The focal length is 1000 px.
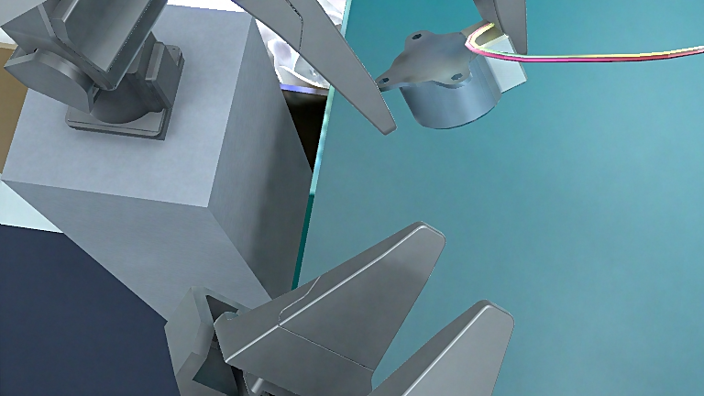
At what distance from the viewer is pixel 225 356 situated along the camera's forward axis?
1.014ft

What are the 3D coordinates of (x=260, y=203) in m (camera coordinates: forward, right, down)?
(0.766, -0.069, 0.005)

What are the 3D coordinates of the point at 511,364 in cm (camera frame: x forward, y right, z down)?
(57.5, 9.2, 9.5)

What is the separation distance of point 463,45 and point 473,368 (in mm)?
82

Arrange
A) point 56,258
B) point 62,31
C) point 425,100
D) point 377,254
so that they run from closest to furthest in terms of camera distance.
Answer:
point 425,100
point 377,254
point 62,31
point 56,258

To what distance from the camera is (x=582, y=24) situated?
2.118 ft

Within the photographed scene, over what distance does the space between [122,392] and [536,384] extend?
89.1 centimetres

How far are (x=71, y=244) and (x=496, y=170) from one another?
948 millimetres

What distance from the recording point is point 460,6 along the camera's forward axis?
659 mm

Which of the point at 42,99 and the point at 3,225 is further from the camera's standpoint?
the point at 3,225

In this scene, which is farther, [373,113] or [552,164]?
[552,164]

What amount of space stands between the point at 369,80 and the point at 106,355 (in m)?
1.196

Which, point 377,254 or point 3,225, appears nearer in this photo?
point 377,254

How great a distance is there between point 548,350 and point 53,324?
3.186 ft

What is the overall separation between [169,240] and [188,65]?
0.437 feet

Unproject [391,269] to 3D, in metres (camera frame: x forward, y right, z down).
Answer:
(0.303, 0.012, 0.022)

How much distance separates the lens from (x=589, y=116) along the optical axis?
0.623m

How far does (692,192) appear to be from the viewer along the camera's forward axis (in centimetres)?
60.0

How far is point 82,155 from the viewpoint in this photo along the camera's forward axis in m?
0.651

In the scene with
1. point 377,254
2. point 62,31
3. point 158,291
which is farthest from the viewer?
point 158,291

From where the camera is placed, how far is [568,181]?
0.610 metres

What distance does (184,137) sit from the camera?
64.8 centimetres

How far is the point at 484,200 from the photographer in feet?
2.005
